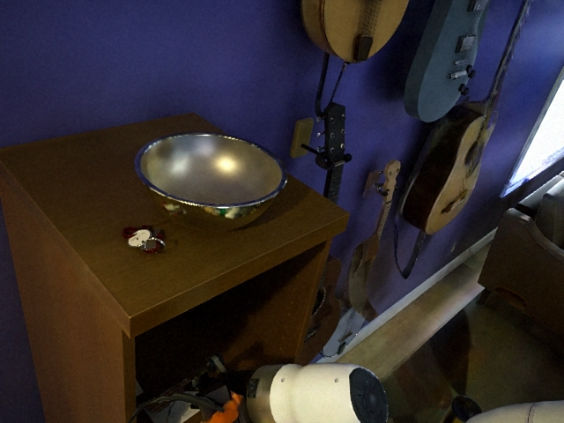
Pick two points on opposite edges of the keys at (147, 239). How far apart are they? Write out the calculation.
Physical size ≈ 4.3 cm
Edge pixels: (128, 239), (163, 239)
Apparent size = 163 - 128 = 35 px
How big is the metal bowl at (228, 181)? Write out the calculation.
Physical size ≈ 17.8 cm
Edge pixels: (136, 173), (280, 189)
Apparent size = √((280 - 136)² + (189 - 173)²) = 145 px
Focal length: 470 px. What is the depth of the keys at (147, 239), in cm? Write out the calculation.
Distance from the camera = focal length · physical size / apparent size = 470 · 4.3 / 35 = 57.7 cm
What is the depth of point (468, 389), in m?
2.322
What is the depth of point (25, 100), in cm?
71.5
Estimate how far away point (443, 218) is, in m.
1.813
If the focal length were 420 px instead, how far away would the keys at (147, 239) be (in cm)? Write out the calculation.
Distance from the camera = focal length · physical size / apparent size = 420 · 4.3 / 35 = 51.6 cm
